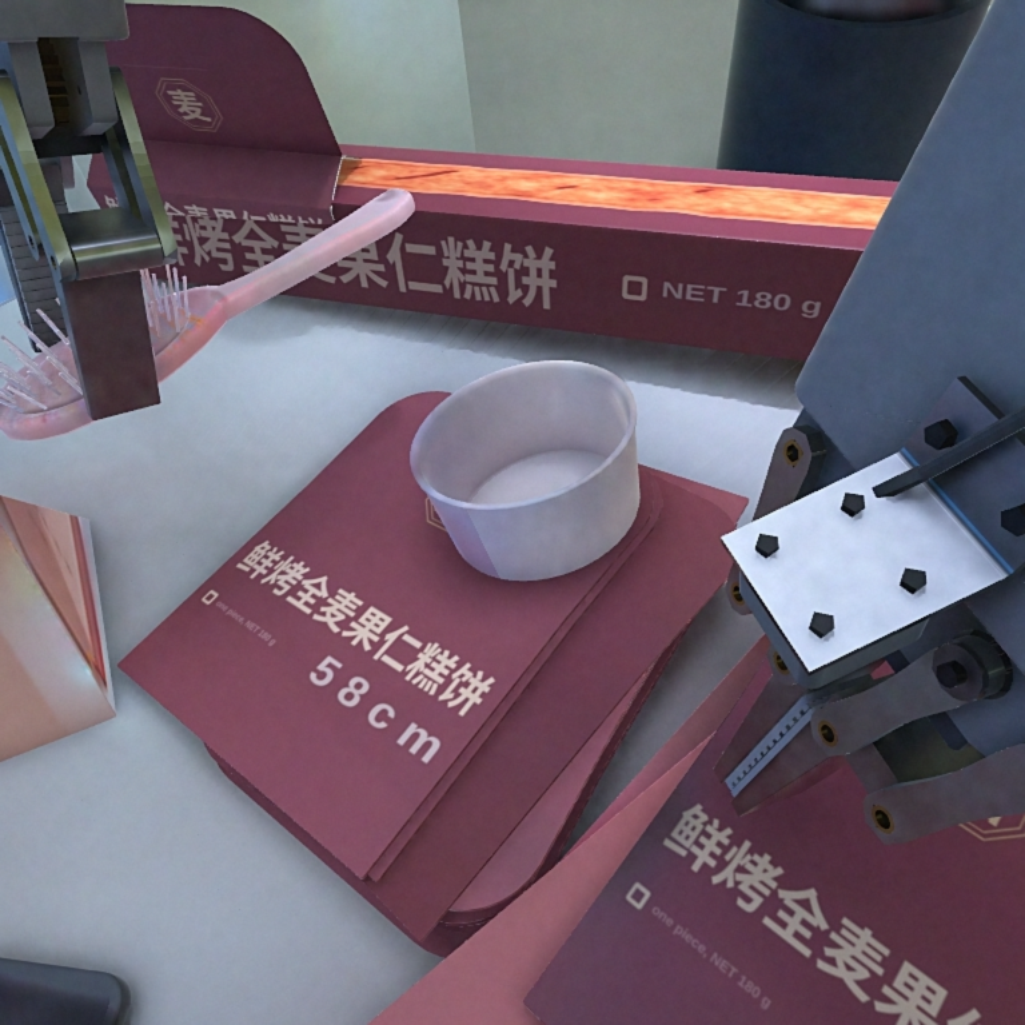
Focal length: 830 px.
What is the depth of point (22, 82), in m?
0.215
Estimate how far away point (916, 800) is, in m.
0.165
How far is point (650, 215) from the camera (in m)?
0.390
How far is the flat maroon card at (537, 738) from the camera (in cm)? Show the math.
Actual size ≈ 19.6 cm
Edges: (405, 925), (707, 500)
Apparent size = √((707 - 405)² + (925 - 500)²) = 521 px
Distance from the camera = focal length × actual size / apparent size = 830 × 19.6 / 521 = 31.2 cm
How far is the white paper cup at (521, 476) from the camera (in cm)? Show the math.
Actual size ≈ 8.2 cm
Edges: (440, 517), (636, 419)
Apparent size = √((636 - 440)² + (517 - 419)²) = 219 px
Distance from the camera = focal length × actual size / apparent size = 830 × 8.2 / 219 = 31.1 cm
